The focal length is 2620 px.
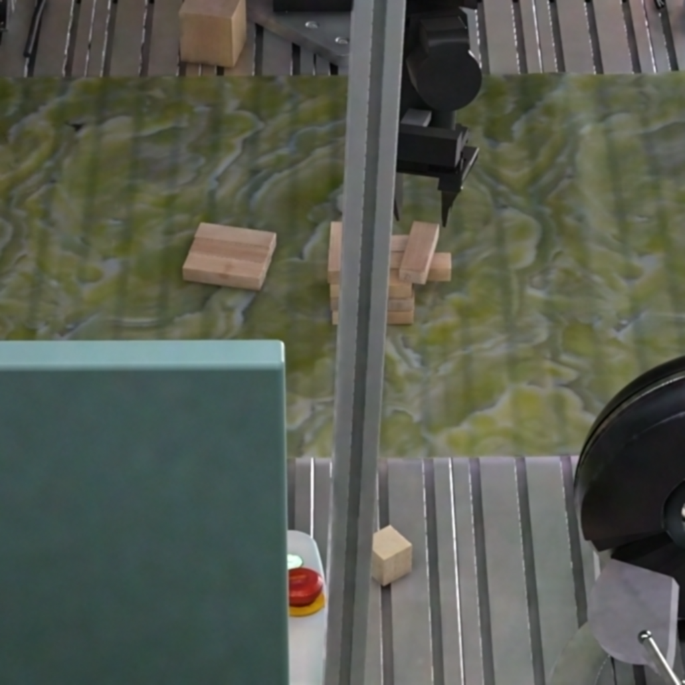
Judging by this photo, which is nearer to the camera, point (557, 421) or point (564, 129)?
point (557, 421)

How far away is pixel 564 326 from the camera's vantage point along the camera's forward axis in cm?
242.0

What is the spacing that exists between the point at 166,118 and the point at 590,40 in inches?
18.51

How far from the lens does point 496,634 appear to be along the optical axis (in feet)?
6.942

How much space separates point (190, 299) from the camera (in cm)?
245.1

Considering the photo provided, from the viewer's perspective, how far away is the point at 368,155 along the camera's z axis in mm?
1620

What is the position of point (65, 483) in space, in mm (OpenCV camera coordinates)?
(-167, 85, 1579)

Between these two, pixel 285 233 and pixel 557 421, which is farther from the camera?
pixel 285 233

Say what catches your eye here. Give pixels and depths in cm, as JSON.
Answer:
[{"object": "wooden block", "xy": [420, 246], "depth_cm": 241.5}]

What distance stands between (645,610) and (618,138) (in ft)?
2.552

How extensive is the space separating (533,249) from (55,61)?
0.586 meters

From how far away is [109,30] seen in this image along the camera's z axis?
2.829 metres

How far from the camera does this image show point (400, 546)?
7.056ft

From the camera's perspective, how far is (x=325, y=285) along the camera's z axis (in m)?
2.467

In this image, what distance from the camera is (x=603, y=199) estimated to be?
101.29 inches

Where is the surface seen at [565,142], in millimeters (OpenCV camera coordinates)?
(225, -203, 2645)

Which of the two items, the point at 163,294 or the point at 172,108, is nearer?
the point at 163,294

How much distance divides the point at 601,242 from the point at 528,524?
39.4 cm
